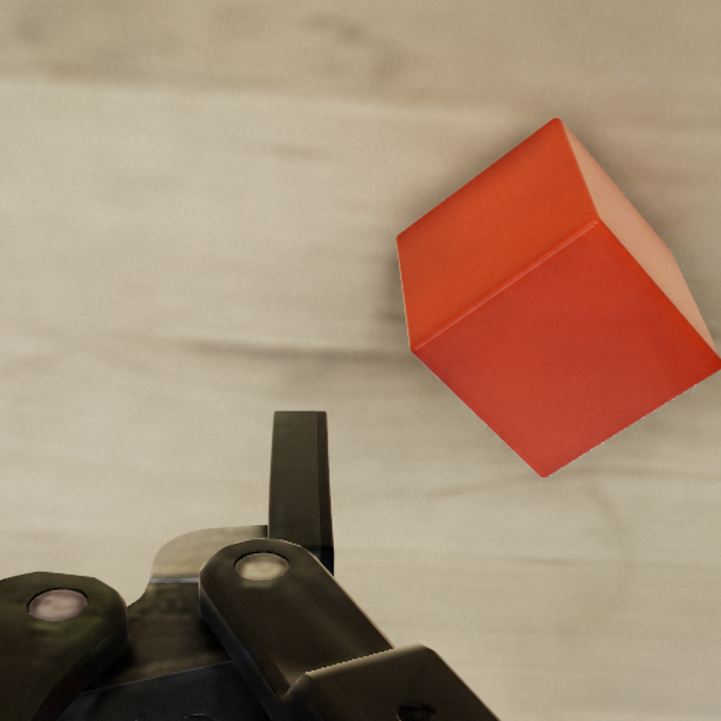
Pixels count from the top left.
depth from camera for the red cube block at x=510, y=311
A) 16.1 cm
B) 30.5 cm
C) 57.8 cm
A)
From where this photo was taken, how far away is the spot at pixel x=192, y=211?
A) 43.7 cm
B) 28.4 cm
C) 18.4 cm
C)
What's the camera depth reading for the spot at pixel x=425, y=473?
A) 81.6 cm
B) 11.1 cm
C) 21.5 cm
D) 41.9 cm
C)
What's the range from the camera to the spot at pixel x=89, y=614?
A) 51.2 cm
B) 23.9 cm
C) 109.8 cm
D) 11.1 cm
D)
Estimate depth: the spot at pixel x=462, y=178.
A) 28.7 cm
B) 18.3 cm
B)
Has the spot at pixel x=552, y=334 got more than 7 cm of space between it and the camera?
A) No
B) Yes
B)
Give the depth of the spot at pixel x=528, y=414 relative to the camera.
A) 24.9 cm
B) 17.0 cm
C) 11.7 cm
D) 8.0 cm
B)
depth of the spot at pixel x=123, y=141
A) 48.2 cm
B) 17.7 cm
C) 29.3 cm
B)
